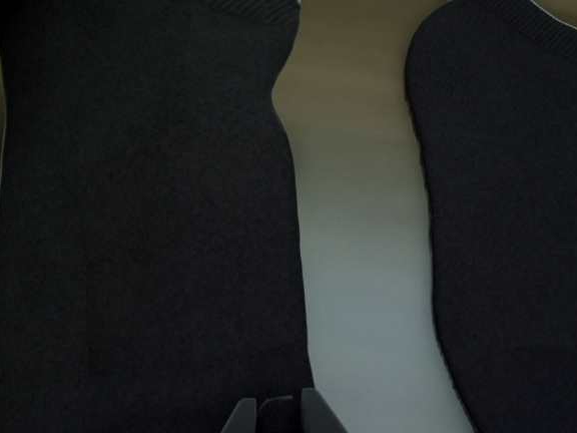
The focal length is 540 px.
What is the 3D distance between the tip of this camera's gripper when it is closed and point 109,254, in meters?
0.056

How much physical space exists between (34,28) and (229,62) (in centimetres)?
6.2

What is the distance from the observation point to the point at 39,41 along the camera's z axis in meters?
0.148

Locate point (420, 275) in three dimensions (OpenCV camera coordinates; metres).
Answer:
(0.049, 0.022, 0.204)

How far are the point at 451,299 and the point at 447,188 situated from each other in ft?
0.142

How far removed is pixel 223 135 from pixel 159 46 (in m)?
0.038

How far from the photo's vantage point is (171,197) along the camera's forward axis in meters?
0.120

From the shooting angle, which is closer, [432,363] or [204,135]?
[204,135]

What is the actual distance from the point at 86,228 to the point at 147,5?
0.065 m

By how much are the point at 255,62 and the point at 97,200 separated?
53mm

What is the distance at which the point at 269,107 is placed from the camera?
12.7 cm

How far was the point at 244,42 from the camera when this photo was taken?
5.50 inches

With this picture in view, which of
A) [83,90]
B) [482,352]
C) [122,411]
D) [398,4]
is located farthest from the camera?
[398,4]

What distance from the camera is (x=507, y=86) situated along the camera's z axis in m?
0.230

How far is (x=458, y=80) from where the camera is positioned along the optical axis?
0.230 meters

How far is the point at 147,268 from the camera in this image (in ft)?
0.404

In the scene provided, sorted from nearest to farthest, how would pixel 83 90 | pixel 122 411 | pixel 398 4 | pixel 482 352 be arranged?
pixel 122 411, pixel 83 90, pixel 482 352, pixel 398 4

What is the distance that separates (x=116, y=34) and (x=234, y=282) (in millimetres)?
79

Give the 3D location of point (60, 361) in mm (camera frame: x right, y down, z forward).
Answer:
(-55, 35, 127)

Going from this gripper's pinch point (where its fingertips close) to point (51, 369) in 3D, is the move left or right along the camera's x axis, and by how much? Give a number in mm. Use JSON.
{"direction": "left", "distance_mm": 55}

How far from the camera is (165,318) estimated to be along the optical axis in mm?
120

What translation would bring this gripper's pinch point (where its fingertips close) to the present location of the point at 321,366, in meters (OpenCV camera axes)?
(0.013, 0.012, 0.081)

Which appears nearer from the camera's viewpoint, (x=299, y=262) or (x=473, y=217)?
(x=299, y=262)

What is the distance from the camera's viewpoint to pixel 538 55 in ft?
0.775

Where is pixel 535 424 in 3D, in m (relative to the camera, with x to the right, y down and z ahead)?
(0.079, 0.067, 0.179)

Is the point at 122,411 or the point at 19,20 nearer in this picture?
the point at 122,411
